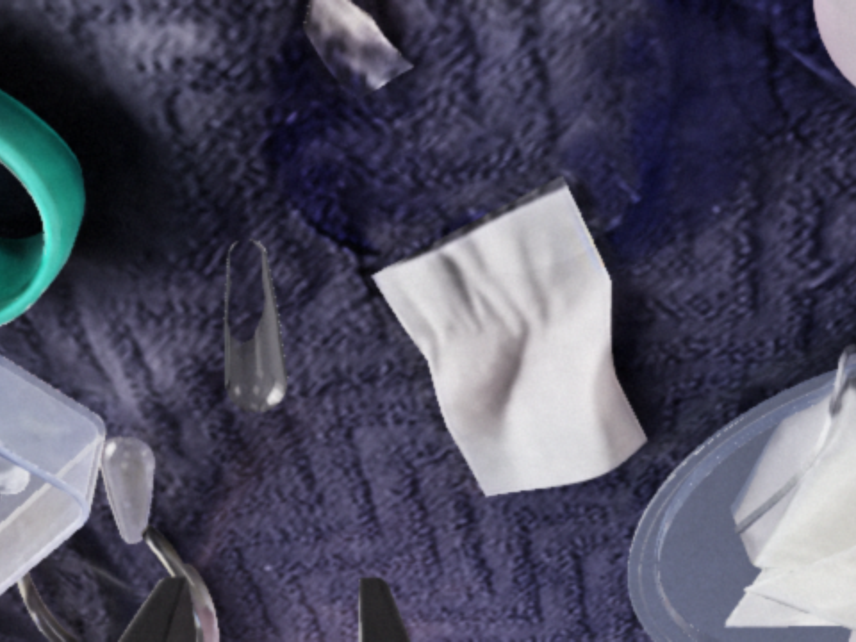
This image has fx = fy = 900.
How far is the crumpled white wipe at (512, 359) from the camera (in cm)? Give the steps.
Real size ≈ 3.5 cm
Edges: (437, 397), (609, 310)
Size in the image = sqrt((609 - 437)^2 + (397 - 310)^2) = 193 px
Depth = focal length * real size / size in the image = 900 * 3.5 / 193 = 16.3 cm
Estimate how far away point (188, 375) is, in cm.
15.7
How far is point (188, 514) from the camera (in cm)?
18.2
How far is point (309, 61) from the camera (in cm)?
12.8
